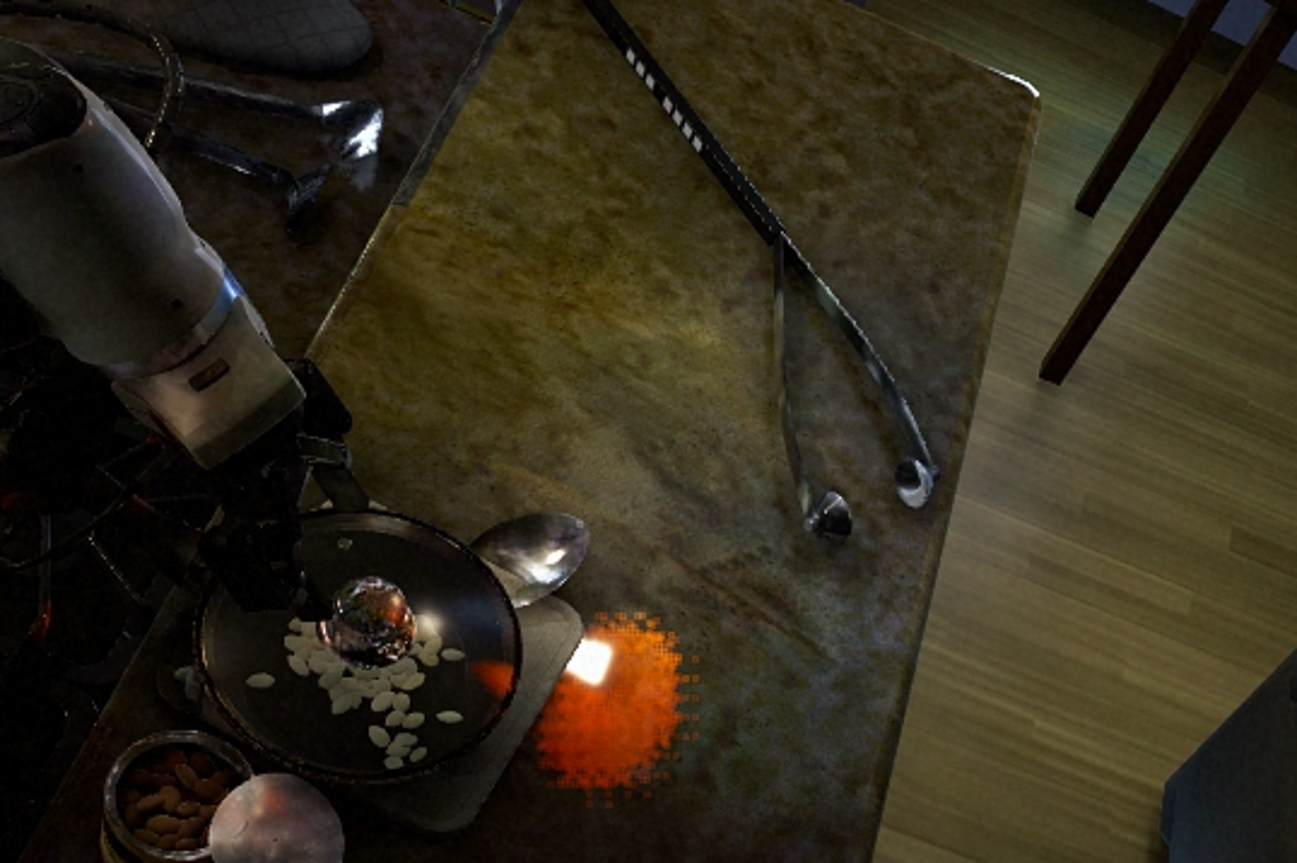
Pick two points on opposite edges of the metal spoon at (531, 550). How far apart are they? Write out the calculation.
Real size ~ 6.0 cm
Opposite edges: (506, 570), (576, 517)
Size in pixels = sqrt((576 - 506)**2 + (570 - 517)**2) = 88 px
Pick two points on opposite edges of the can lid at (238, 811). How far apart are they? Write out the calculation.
Real size ~ 12.3 cm
Opposite edges: (101, 824), (329, 803)
Size in pixels = sqrt((329 - 101)**2 + (824 - 803)**2) = 229 px
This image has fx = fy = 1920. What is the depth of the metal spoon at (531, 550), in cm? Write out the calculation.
Distance = focal length * real size / size in pixels = 1920 * 6.0 / 88 = 130.9 cm
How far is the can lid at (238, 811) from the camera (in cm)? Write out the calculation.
Distance = focal length * real size / size in pixels = 1920 * 12.3 / 229 = 103.1 cm
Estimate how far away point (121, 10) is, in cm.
169.9
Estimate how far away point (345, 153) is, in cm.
170.7
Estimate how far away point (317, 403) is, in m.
1.123
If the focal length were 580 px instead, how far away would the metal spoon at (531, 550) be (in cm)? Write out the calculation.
Distance = focal length * real size / size in pixels = 580 * 6.0 / 88 = 39.5 cm
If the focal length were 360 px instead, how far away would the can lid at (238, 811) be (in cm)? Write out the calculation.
Distance = focal length * real size / size in pixels = 360 * 12.3 / 229 = 19.3 cm
